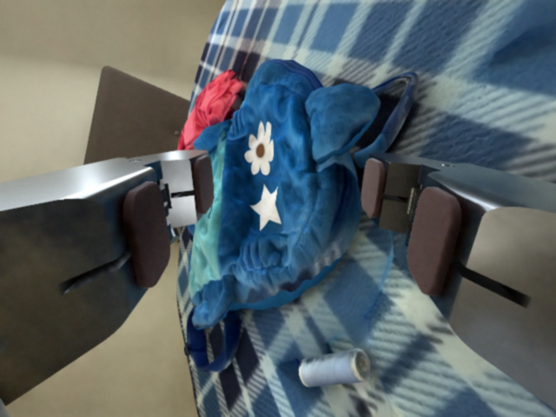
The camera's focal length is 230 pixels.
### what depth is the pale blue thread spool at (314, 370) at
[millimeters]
Its depth is about 195 mm.

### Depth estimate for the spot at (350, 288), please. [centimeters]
I'd estimate 20.2 cm.

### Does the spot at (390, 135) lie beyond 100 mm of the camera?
yep

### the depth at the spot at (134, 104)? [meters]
Somewhere near 0.675 m.

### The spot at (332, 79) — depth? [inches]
Around 10.0 in.

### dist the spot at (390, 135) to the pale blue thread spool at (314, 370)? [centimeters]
Looks like 20.2 cm.

